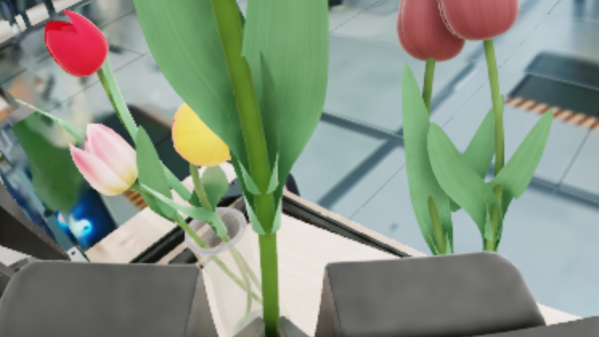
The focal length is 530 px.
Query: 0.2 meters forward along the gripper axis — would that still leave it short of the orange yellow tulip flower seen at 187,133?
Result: No.
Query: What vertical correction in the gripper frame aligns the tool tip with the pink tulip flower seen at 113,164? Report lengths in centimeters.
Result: Move 4.0 centimeters down.
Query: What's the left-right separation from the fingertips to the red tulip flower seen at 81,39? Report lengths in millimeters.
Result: Probably 119 millimeters left.
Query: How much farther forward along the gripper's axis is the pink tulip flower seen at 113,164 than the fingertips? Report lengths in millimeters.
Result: 154 millimeters ahead.
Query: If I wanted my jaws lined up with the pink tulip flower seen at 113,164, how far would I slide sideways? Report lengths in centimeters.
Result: Looks like 9.3 centimeters left.
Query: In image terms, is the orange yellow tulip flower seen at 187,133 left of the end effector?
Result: Yes.
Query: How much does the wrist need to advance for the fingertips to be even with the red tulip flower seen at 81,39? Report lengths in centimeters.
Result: About 20.5 centimeters along the axis.
